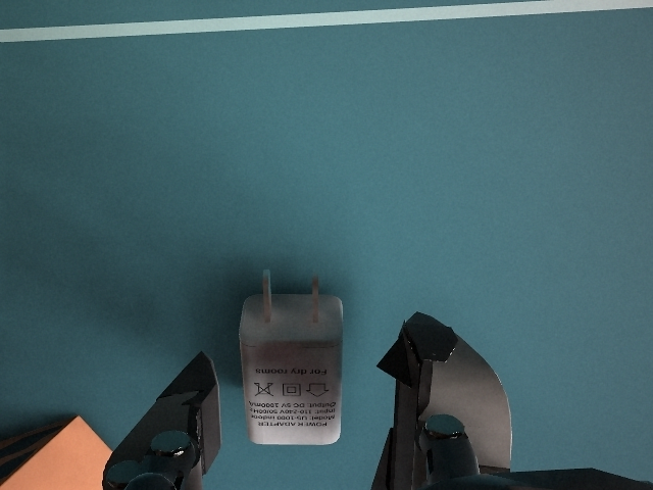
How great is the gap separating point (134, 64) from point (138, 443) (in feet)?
0.29

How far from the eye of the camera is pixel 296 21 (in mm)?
158

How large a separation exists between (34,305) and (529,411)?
0.17 metres

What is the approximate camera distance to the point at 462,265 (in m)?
0.20

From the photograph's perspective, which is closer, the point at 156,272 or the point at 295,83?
the point at 295,83

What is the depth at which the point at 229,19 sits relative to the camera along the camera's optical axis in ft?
0.52

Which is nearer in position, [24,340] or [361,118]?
[361,118]

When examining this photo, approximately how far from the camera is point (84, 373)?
219 millimetres

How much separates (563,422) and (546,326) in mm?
44

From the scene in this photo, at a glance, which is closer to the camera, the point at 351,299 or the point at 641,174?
the point at 641,174

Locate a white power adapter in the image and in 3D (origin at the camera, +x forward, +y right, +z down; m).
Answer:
(308,374), at (0.189, -0.005, 0.036)

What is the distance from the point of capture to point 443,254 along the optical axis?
0.635 ft

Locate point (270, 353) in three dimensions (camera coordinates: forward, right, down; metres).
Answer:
(0.185, -0.015, 0.030)

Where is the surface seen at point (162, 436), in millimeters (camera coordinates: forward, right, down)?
(140, -34, 40)

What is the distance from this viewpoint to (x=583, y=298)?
0.662ft

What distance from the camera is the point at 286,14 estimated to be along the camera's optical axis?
0.16m

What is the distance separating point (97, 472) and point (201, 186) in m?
0.12

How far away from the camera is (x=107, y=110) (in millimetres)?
170
